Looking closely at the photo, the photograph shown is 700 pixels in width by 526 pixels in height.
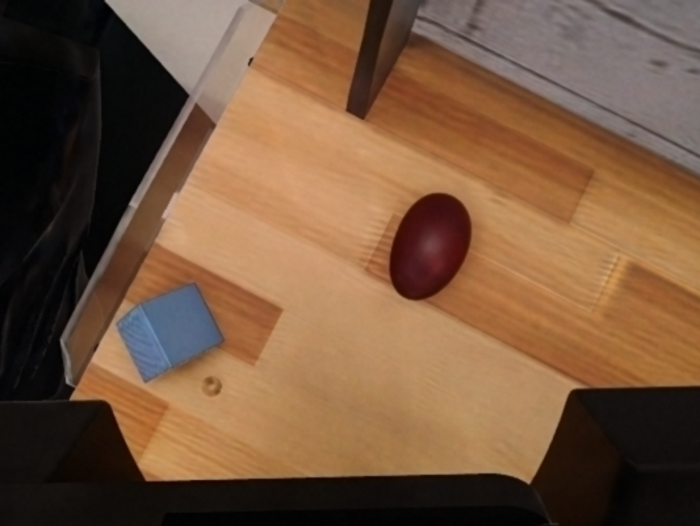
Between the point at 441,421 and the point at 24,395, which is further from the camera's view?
the point at 24,395

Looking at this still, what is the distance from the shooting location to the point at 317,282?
229 millimetres

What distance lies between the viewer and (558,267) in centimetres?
23.1

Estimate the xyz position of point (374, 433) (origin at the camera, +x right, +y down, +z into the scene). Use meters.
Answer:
(0.011, 0.074, 0.225)

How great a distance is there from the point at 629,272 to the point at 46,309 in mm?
361

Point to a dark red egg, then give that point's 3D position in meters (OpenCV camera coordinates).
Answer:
(420,238), at (0.030, -0.010, 0.217)

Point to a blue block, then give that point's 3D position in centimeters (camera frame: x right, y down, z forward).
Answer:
(150,332), at (-8.1, 2.8, 20.6)

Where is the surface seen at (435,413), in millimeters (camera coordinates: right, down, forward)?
(37, 66, 226)

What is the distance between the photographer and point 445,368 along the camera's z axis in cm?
22.8

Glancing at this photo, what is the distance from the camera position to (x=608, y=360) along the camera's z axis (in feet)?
0.753

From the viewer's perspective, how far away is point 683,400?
5.0 cm

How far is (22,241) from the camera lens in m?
0.293

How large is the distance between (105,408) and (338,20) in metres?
0.225

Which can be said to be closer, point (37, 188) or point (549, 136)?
point (549, 136)

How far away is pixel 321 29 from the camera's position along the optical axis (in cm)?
23.6

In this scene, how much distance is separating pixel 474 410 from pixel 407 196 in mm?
99

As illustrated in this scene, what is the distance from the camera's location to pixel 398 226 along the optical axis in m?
0.230

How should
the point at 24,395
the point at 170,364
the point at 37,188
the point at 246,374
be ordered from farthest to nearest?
the point at 24,395 > the point at 37,188 > the point at 246,374 > the point at 170,364

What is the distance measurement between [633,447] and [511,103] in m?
0.216
